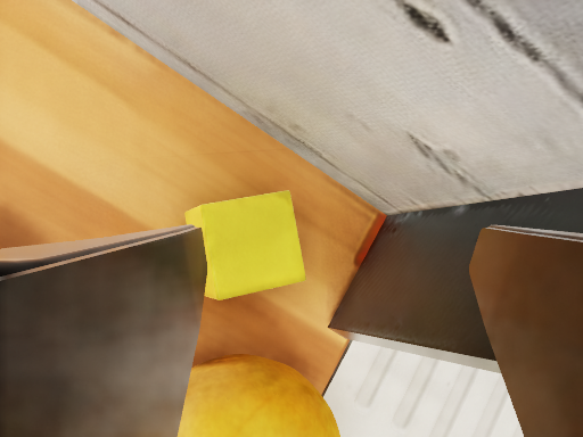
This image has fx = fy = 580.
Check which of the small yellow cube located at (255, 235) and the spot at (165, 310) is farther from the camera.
Between the small yellow cube located at (255, 235) and the spot at (165, 310), the greater distance from the camera belongs to the small yellow cube located at (255, 235).
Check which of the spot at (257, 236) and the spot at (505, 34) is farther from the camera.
Between the spot at (257, 236) and the spot at (505, 34), the greater distance from the camera belongs to the spot at (257, 236).
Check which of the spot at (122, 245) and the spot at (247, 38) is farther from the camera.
Between the spot at (122, 245) and the spot at (247, 38), the greater distance from the camera belongs to the spot at (247, 38).
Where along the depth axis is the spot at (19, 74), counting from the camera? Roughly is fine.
The camera is separated from the spot at (19, 74) by 19 cm.
